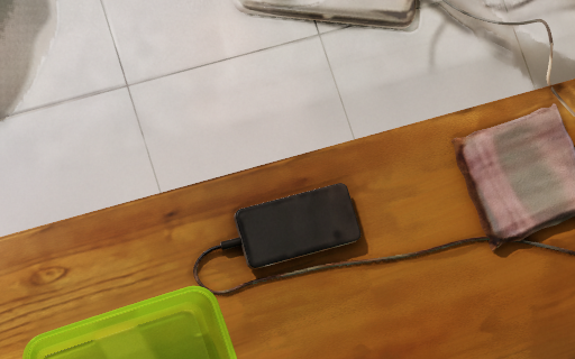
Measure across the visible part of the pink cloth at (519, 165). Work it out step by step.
Physical size: about 14.9 cm
Edges: (503, 123), (543, 228)
Apparent size = sqrt((543 - 503)^2 + (228 - 123)^2) = 112 px
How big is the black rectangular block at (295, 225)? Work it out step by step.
Physical size: about 17.6 cm
Edges: (221, 246), (353, 210)
Apparent size = sqrt((353 - 221)^2 + (246 - 210)^2) = 137 px
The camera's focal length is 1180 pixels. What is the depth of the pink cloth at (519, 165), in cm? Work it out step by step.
Distance = focal length * physical size / apparent size = 1180 * 14.9 / 112 = 157.0 cm
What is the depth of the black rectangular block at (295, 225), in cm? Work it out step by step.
Distance = focal length * physical size / apparent size = 1180 * 17.6 / 137 = 151.6 cm
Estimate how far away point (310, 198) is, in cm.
151.3
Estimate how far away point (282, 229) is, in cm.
149.9
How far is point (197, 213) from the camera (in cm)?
150.7
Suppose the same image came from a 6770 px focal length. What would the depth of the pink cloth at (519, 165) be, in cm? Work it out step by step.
Distance = focal length * physical size / apparent size = 6770 * 14.9 / 112 = 900.7 cm
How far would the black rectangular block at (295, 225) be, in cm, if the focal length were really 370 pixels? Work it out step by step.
Distance = focal length * physical size / apparent size = 370 * 17.6 / 137 = 47.5 cm
